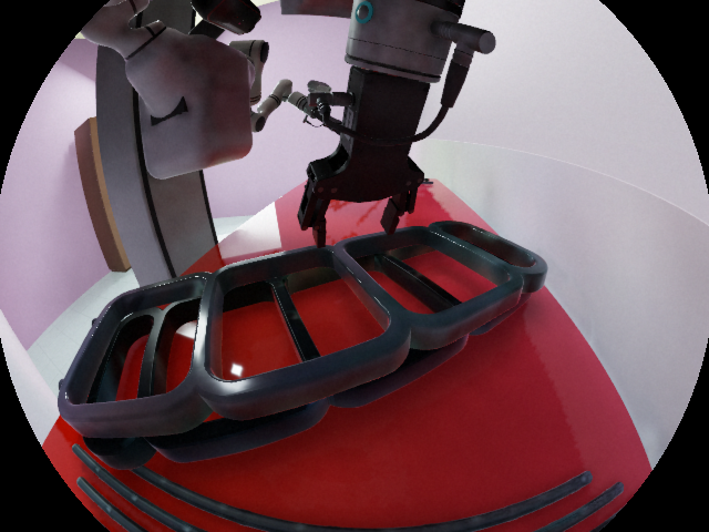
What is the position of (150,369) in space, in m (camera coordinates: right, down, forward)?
(-0.167, 0.085, 0.143)

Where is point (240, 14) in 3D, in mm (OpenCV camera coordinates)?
(-209, -462, 255)

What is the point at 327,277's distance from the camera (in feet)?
0.994

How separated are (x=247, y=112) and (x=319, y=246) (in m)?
0.428

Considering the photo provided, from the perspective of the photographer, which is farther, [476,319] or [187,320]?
[187,320]

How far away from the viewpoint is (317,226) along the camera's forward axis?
19.4 cm

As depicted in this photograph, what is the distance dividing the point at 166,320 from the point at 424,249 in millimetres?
353

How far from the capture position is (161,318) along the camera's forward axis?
20.2 centimetres

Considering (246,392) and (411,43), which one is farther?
(246,392)

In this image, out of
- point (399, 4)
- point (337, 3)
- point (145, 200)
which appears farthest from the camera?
point (145, 200)

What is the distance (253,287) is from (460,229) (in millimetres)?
293

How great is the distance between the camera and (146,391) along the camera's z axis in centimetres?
12.3

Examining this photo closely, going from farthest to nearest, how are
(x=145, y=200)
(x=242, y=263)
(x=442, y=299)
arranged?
(x=145, y=200) > (x=242, y=263) > (x=442, y=299)

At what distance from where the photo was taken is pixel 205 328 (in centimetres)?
15.8

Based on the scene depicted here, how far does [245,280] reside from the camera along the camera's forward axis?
0.838 ft

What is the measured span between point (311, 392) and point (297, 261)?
0.171 m

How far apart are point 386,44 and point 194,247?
623mm

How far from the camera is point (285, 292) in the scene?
0.245 metres

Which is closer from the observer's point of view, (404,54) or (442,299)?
(404,54)

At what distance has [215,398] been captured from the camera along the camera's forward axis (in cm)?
10.7

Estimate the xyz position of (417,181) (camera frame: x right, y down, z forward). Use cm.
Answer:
(4.9, -6.6, 18.3)

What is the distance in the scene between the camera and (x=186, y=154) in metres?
0.325

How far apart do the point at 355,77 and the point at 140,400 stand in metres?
0.228
